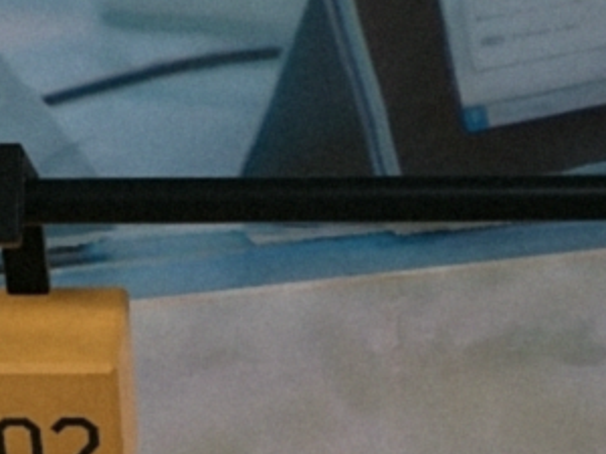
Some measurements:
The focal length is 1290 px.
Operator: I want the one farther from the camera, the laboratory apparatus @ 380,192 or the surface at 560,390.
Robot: surface at 560,390
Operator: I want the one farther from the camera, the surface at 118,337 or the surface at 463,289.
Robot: surface at 463,289
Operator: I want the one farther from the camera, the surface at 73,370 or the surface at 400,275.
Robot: surface at 400,275
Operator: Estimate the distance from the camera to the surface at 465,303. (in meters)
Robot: 0.534
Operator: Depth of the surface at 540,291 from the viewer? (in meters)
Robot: 0.543
